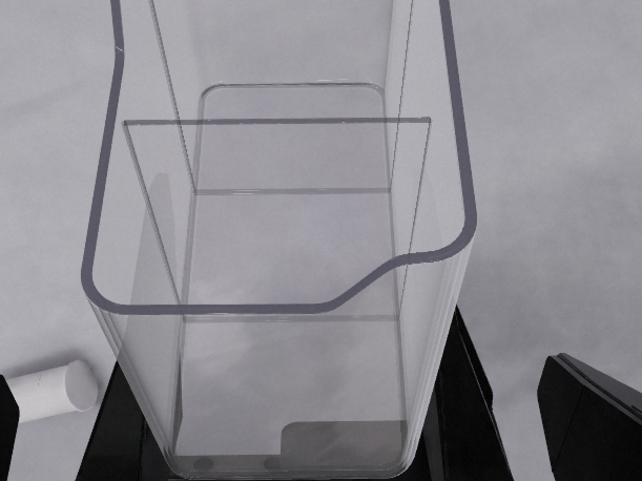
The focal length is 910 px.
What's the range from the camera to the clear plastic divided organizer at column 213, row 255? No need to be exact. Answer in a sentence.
From where the picture was taken, the clear plastic divided organizer at column 213, row 255 is about 0.21m away.
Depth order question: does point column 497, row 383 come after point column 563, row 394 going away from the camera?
yep
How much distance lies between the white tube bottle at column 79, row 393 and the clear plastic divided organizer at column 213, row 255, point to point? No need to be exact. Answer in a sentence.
The distance separating the white tube bottle at column 79, row 393 and the clear plastic divided organizer at column 213, row 255 is roughly 0.28m.
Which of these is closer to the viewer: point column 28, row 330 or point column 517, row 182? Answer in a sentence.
Of point column 517, row 182 and point column 28, row 330, the one nearer the lens is point column 517, row 182.
